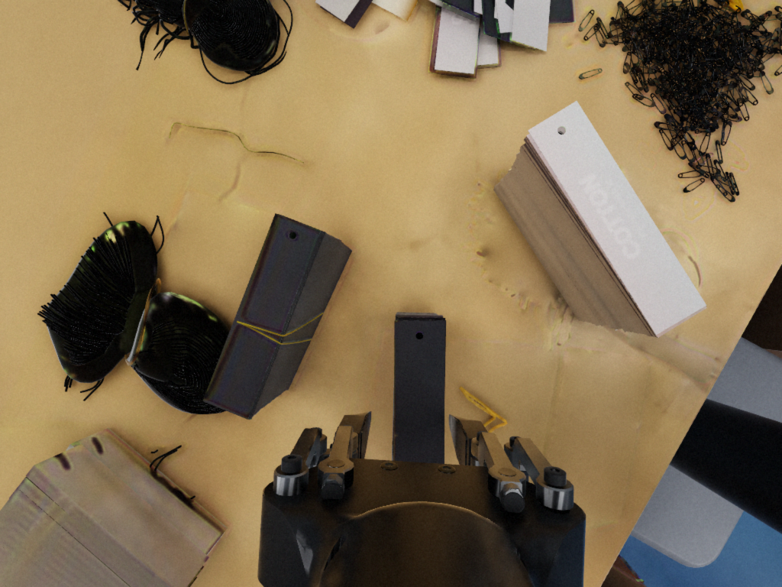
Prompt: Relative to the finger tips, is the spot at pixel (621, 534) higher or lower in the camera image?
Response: The spot at pixel (621, 534) is lower in the camera image.

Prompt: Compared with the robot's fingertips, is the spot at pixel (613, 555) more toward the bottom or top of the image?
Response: The spot at pixel (613, 555) is nearer the bottom of the image than the robot's fingertips.

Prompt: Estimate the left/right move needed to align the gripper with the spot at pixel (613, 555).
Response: To line the gripper up with the spot at pixel (613, 555), it needs to move 16.5 cm right.

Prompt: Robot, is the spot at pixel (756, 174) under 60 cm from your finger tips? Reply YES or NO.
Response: YES.

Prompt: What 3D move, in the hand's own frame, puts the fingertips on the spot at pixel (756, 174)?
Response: The hand-frame displacement from the fingertips to the spot at pixel (756, 174) is 28.1 cm right, 17.2 cm up and 7.9 cm forward.

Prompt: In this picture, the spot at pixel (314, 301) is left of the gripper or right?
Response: To center on the spot at pixel (314, 301), the arm must translate left.

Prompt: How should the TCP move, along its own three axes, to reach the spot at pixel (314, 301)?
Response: The hand-frame displacement from the fingertips to the spot at pixel (314, 301) is 6.9 cm left, 7.0 cm up and 4.4 cm forward.

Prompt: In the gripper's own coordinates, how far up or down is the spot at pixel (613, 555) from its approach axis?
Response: For the arm to point straight at the spot at pixel (613, 555), its up/down shift in the gripper's own frame is 13.3 cm down.

